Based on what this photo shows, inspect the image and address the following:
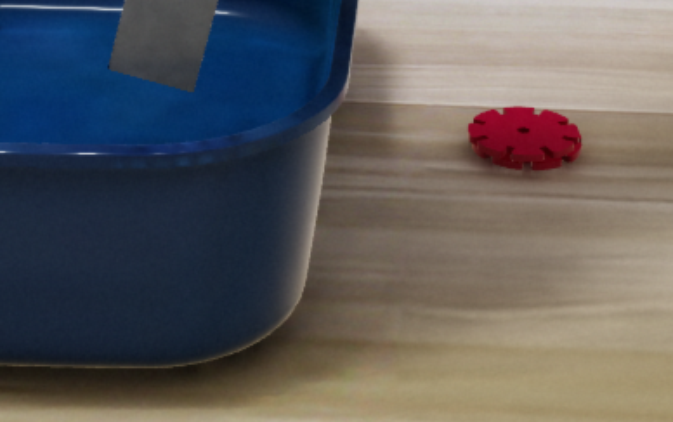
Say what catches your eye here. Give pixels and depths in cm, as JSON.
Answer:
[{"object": "red notched disc", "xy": [495, 141], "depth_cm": 65.6}]

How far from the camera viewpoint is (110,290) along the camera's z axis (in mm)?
532

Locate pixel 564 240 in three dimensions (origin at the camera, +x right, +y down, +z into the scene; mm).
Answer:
(62, 8, 616)

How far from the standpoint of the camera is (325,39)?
0.709 meters

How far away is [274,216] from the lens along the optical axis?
0.537 m

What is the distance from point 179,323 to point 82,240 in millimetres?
33

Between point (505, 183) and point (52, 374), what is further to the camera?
point (505, 183)

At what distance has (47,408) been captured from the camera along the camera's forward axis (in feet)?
1.765

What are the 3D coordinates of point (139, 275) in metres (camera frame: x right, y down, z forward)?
(-0.046, 0.015, 0.530)

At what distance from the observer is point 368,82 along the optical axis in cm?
70.3

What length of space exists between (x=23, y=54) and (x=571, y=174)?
0.179m

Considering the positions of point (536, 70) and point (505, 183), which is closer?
point (505, 183)

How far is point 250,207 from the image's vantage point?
529 millimetres

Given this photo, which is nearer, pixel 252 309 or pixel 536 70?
pixel 252 309

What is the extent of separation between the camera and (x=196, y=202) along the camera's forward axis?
52.1 cm

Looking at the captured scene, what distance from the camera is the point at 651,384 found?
55.3 cm

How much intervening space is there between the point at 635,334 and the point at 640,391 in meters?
0.027

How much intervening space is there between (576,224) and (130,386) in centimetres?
14.4
